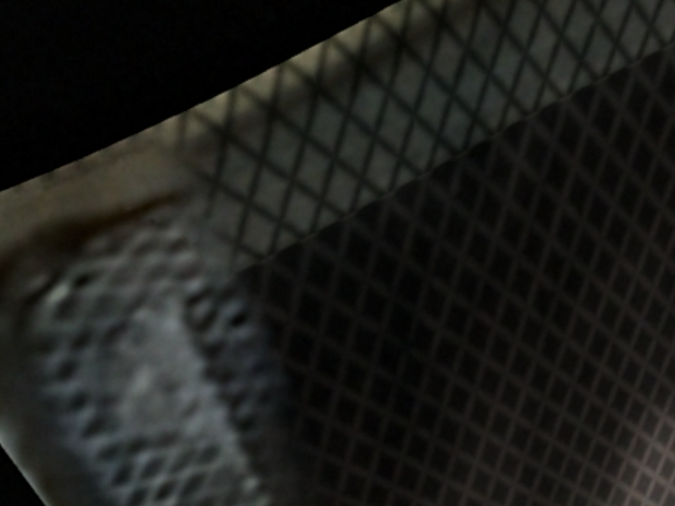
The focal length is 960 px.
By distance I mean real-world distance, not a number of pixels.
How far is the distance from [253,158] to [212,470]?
0.031m

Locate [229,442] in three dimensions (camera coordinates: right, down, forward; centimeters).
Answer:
(-1.0, 1.7, 8.5)

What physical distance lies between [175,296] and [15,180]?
15 millimetres

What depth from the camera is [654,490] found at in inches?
4.73

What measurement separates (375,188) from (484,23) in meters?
0.016

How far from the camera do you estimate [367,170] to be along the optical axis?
77 millimetres

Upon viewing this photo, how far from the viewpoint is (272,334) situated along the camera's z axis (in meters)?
0.081

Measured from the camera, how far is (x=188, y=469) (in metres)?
0.084

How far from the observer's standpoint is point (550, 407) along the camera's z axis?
104 millimetres

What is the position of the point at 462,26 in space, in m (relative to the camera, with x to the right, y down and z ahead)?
(0.010, -0.017, 0.074)

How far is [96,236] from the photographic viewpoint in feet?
0.220

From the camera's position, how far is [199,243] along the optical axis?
0.072m

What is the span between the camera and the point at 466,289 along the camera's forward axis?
0.295 feet

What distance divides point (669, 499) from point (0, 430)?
0.087 m

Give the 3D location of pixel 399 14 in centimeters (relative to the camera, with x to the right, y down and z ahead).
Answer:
(0.5, -1.7, 7.0)

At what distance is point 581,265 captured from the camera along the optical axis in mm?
95

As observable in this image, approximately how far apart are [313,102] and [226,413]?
0.029m
